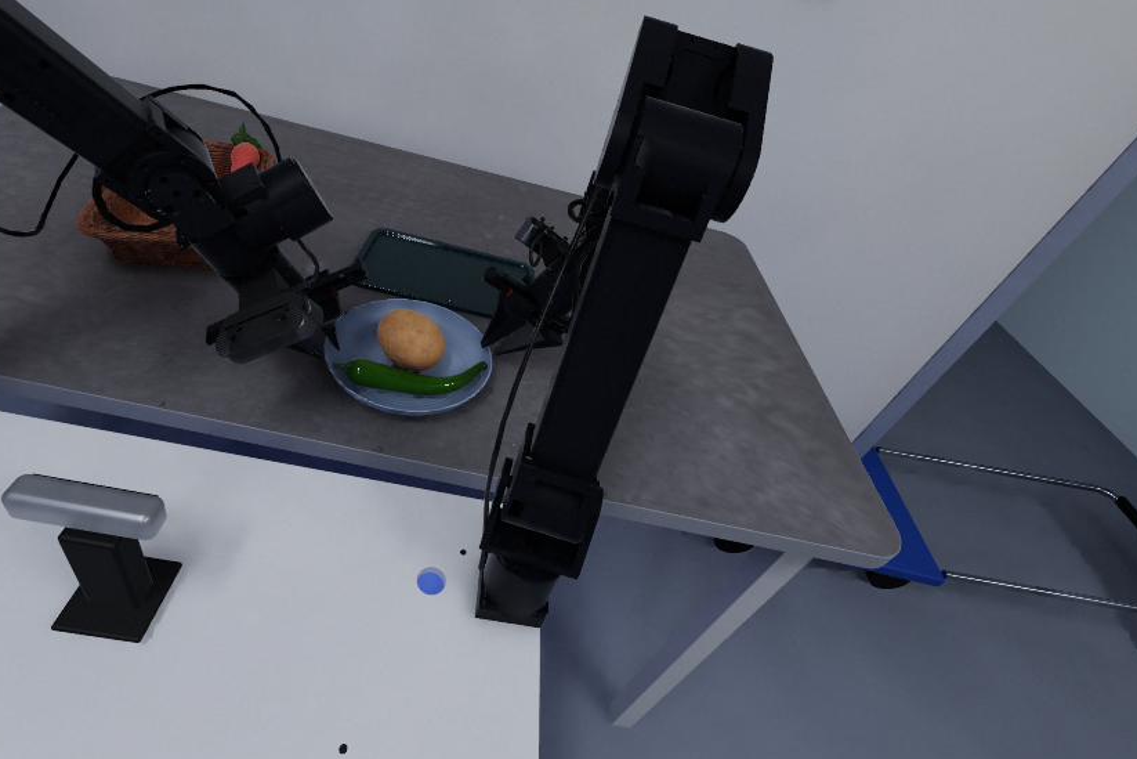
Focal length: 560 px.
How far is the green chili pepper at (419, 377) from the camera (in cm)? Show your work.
Physical span: about 14.2 cm
Endpoints: (346, 376), (473, 379)
Apparent span = sqrt((473 - 346)^2 + (379 - 376)^2) = 127 px
Distance from the camera = focal length * physical span / apparent span = 560 * 14.2 / 127 = 62.6 cm
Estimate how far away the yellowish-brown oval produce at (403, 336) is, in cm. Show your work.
Physical span: about 8.6 cm
Endpoints: (378, 324), (442, 356)
Apparent span = sqrt((442 - 378)^2 + (356 - 324)^2) = 72 px
Distance from the camera = focal length * physical span / apparent span = 560 * 8.6 / 72 = 66.9 cm
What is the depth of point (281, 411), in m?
0.59
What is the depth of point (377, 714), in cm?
40.2
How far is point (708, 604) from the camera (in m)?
0.87
